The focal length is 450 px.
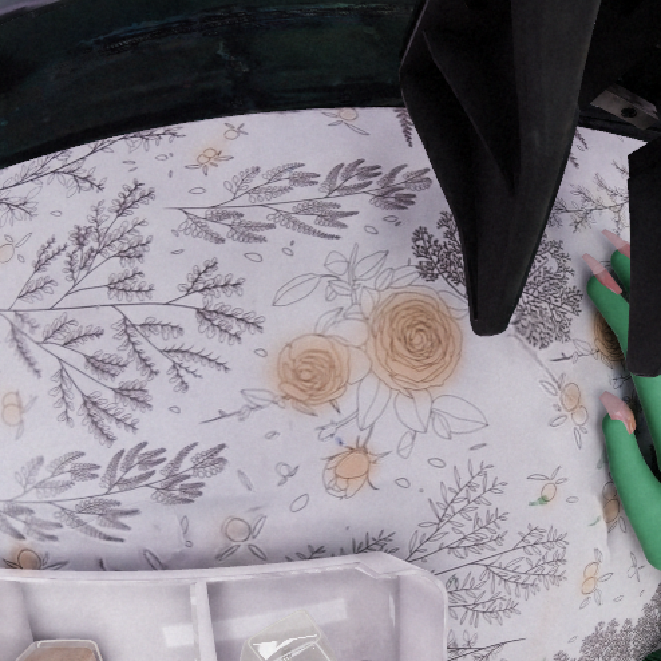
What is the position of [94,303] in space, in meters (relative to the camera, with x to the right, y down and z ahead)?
(-0.090, -0.013, 0.155)

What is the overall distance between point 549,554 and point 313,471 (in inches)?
4.54

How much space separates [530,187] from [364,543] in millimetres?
133

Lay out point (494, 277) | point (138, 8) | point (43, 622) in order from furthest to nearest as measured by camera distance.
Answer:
point (138, 8), point (43, 622), point (494, 277)

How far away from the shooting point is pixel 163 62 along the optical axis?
181 millimetres

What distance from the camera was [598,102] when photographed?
4.80 inches

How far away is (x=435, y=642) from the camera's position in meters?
0.121

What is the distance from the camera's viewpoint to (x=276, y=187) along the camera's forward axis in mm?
175

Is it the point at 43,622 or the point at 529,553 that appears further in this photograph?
the point at 529,553

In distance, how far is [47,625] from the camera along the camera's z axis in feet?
0.409

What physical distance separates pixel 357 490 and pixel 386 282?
3.13 inches

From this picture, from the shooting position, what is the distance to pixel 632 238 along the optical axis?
0.416 feet

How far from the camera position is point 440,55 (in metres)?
0.097

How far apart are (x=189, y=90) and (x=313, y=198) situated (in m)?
0.081

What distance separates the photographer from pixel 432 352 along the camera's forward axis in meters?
0.172

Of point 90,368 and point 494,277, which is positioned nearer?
point 494,277

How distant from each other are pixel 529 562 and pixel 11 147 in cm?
30.2

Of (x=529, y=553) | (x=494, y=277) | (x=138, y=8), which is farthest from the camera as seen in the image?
(x=138, y=8)

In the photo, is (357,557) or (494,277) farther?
(357,557)

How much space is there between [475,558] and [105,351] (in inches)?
6.65

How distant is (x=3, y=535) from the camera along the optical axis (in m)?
0.131

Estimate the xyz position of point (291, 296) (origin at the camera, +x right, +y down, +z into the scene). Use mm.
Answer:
(-15, -13, 167)

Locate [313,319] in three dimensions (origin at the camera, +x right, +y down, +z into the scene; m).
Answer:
(-0.006, -0.004, 0.167)
